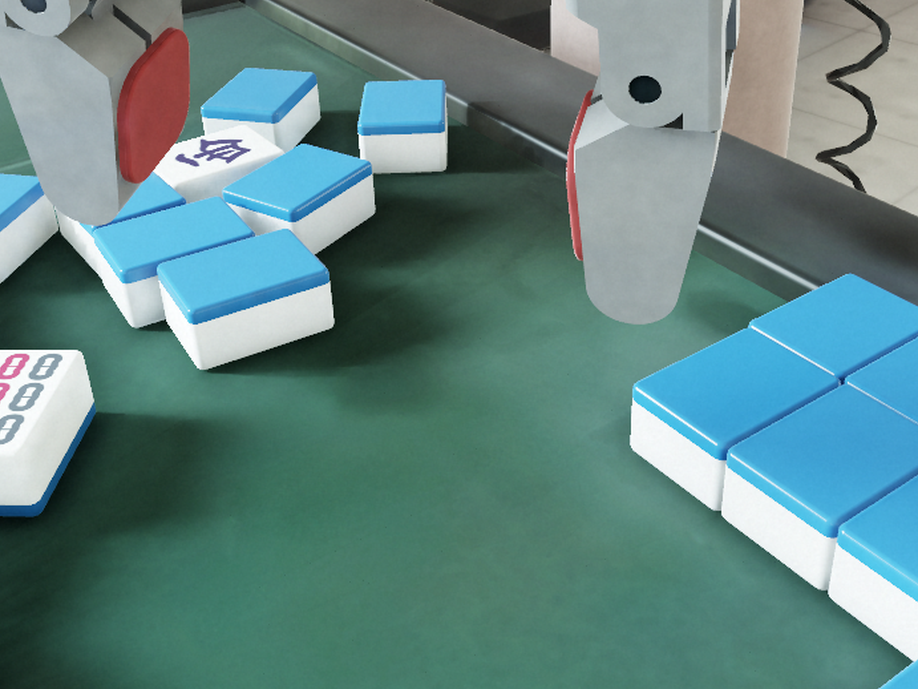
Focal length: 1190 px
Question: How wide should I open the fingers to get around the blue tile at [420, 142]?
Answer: 0.035 m

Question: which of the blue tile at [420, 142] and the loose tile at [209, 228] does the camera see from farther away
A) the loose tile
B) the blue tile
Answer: B

